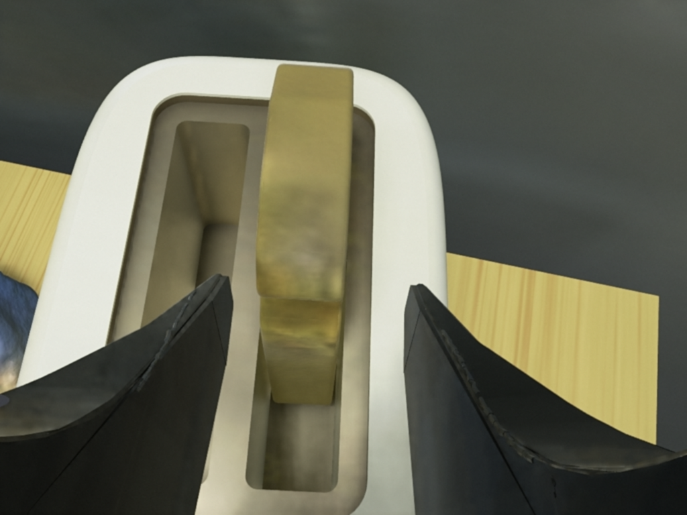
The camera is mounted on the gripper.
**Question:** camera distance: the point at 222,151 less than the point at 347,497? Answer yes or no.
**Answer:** No.

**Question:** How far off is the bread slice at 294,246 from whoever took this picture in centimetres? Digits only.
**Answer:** 19.1

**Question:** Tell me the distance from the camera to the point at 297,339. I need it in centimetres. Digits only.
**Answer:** 22.2

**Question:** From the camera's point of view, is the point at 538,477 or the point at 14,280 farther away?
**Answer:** point at 14,280

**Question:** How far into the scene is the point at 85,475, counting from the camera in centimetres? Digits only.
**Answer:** 7.3

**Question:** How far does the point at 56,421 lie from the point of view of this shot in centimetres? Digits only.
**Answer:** 6.9

